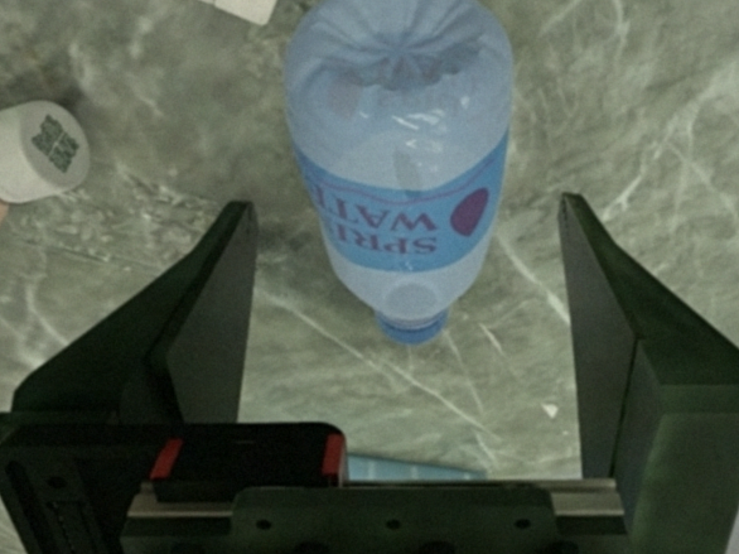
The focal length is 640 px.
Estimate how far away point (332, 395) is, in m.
0.376
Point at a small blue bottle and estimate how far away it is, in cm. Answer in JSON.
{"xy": [389, 172], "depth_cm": 16.2}
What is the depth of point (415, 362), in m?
0.352
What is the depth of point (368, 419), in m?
0.396
